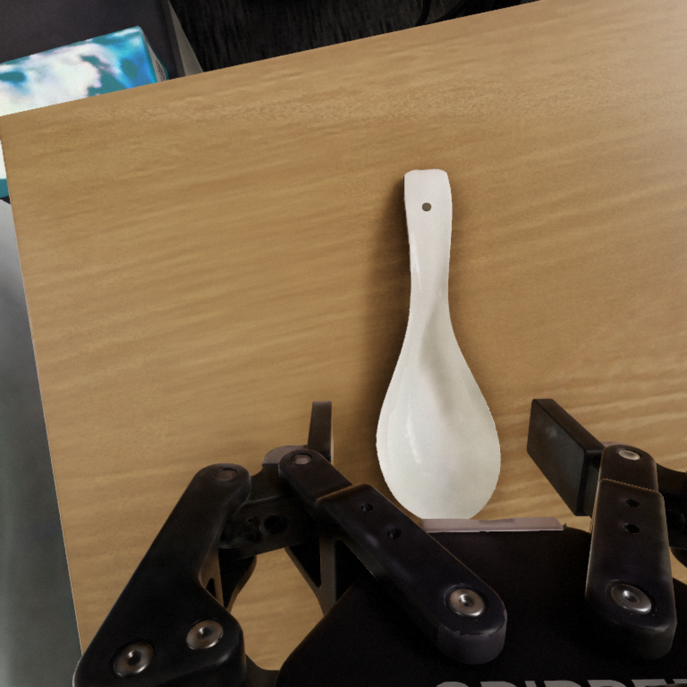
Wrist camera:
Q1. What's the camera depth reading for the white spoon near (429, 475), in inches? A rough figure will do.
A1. About 7 inches

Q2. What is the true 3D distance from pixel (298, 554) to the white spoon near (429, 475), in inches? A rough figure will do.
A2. About 3 inches

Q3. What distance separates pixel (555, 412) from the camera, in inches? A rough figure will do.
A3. About 6 inches

